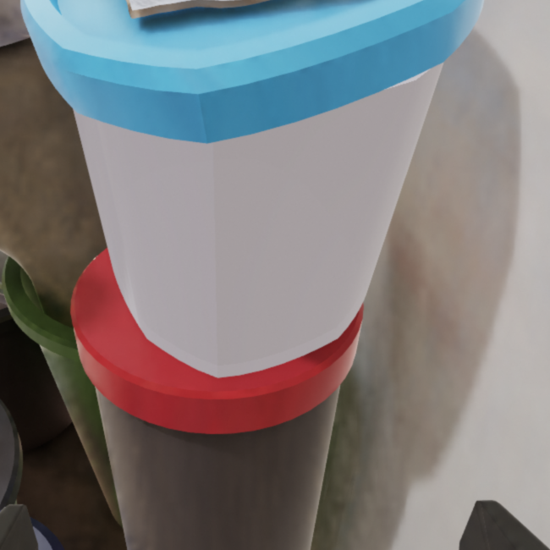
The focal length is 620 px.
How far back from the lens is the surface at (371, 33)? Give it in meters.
Around 0.109 meters.
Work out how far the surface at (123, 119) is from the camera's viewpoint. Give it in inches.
4.5 inches.
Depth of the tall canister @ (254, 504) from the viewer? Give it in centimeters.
Roughly 20.1 centimeters from the viewpoint.
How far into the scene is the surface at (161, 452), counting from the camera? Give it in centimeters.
It's about 18.4 centimeters away.
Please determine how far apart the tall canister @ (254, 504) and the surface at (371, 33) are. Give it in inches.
That's roughly 5.9 inches.
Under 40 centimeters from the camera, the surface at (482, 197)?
Yep
